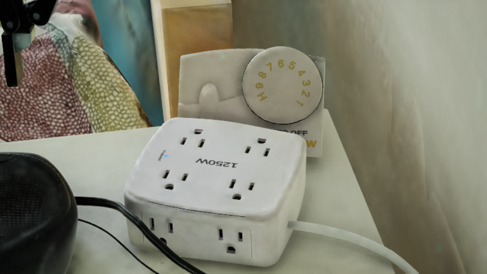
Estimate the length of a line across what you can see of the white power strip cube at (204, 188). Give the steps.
Physical size ~ 11.5 cm
Edge pixels: (128, 178), (302, 202)
Apparent size = sqrt((302 - 128)**2 + (202 - 178)**2) = 176 px
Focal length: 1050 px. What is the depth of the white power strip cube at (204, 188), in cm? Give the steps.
Depth = focal length * physical size / apparent size = 1050 * 11.5 / 176 = 68.6 cm
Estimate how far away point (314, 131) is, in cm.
74.8
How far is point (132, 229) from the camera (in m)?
0.677
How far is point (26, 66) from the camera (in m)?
0.926
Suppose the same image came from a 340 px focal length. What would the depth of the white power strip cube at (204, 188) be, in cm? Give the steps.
Depth = focal length * physical size / apparent size = 340 * 11.5 / 176 = 22.2 cm
